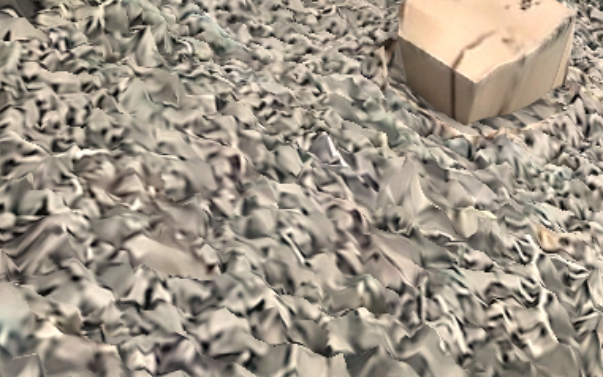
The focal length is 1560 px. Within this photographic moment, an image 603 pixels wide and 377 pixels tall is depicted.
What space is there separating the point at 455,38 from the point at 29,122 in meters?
0.373

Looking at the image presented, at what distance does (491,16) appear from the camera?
1164mm

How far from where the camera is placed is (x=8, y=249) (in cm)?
76.6

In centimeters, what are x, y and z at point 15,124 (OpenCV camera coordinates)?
(-15.8, -3.5, 85.8)

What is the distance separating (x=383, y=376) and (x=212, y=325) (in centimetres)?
8.8

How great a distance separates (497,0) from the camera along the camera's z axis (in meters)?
1.187

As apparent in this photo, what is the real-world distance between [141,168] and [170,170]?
0.057 feet

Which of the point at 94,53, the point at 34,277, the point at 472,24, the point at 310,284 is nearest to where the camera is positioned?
the point at 34,277

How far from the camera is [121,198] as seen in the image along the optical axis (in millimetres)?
835

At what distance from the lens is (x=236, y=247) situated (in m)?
0.823

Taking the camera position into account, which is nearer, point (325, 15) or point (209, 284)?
point (209, 284)

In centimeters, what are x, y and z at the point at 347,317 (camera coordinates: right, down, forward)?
(2.4, 6.6, 80.1)

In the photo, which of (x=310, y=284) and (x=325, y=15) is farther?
(x=325, y=15)

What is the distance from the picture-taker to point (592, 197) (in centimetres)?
104.7

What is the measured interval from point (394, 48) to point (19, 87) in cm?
33.9

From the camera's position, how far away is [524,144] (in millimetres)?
1098

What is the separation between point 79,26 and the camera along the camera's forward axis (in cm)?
98.1
